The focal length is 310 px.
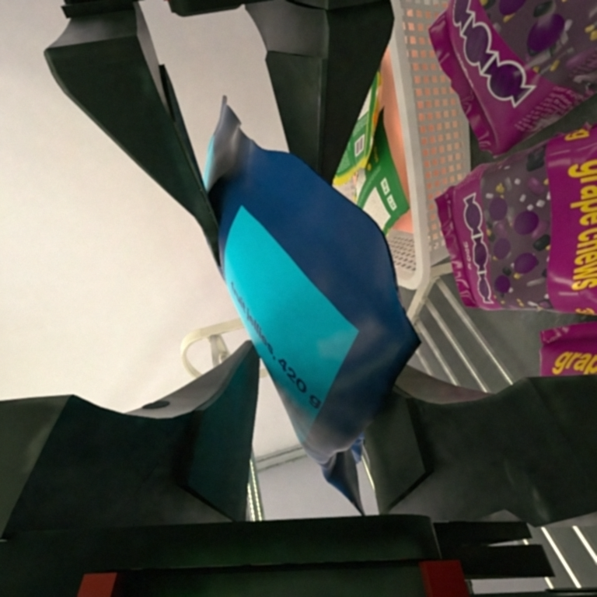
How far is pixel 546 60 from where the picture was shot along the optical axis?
0.195 m

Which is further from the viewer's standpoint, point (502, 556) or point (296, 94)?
point (296, 94)

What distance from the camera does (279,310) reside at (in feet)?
0.282

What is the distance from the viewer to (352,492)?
173 millimetres

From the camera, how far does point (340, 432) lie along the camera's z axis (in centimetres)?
8.9

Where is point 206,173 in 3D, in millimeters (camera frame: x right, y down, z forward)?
(-44, -59, 147)

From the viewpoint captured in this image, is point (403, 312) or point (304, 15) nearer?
point (403, 312)

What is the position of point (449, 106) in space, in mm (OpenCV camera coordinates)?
(162, -205, 330)

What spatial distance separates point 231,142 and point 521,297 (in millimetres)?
256

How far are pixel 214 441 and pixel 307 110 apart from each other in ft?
0.354

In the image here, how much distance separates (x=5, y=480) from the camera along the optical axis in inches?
1.17

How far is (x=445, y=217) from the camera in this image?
324mm

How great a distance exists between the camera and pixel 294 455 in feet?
2.546

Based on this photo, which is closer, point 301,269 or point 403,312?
point 403,312

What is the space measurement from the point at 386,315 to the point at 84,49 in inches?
3.70

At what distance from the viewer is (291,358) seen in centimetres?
8.7

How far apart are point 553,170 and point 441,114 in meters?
0.164
